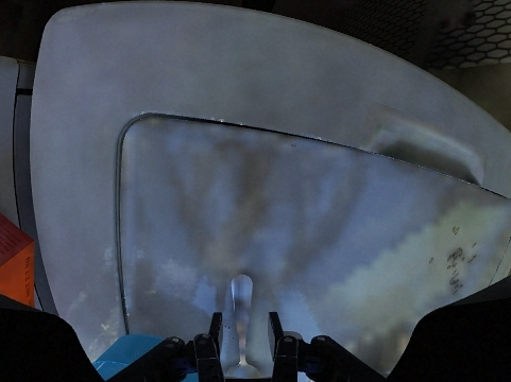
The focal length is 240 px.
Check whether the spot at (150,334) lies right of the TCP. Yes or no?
No
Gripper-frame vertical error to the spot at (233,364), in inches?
Down by 2.8 inches
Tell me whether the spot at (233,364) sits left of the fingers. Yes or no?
Yes
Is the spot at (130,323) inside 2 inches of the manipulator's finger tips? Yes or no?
No
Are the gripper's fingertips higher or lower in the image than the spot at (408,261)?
Lower
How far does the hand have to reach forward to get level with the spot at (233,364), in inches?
Approximately 1.1 inches
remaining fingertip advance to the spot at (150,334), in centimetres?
Approximately 2.0 centimetres
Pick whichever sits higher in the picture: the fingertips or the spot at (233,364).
The fingertips
